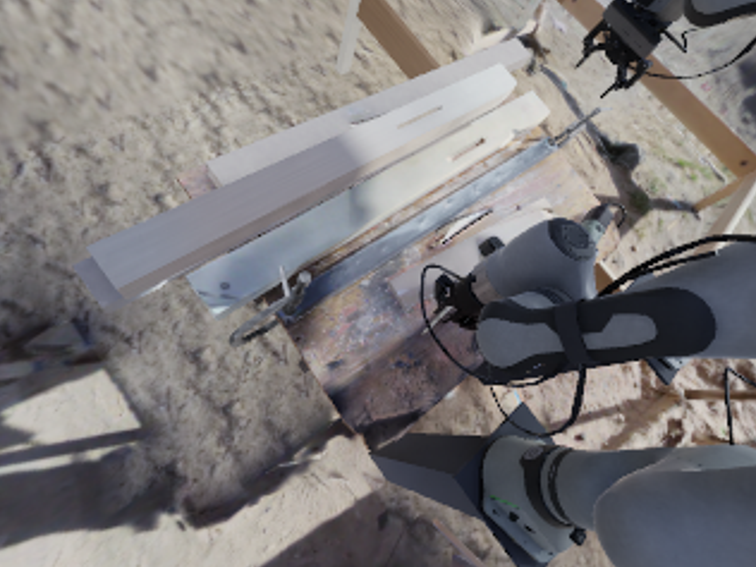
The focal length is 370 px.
Weighing the light wooden plank at column 312, row 178 against the wooden board at column 99, row 278 for camera distance, the nearer is the wooden board.
A gripper closing on the light wooden plank at column 312, row 178 needs an opening of about 9.7 centimetres.
The estimated depth of the metal clamp at column 305, row 278 from the camera is 51.7 centimetres.
